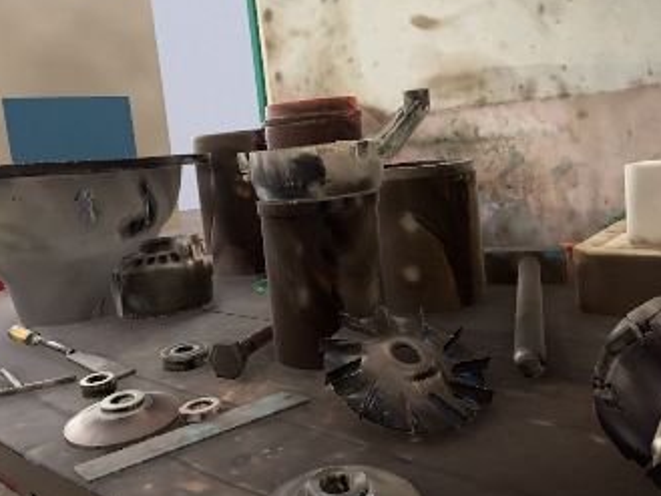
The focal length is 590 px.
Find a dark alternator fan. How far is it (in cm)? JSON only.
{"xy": [412, 400], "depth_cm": 35.9}
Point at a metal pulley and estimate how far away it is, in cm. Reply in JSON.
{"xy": [131, 412], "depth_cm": 39.5}
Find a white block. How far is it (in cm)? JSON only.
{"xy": [649, 195], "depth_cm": 48.7}
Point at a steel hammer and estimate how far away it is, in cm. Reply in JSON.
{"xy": [541, 262], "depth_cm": 62.8}
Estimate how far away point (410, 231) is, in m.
0.567
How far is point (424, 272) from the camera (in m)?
0.568
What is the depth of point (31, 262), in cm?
63.4
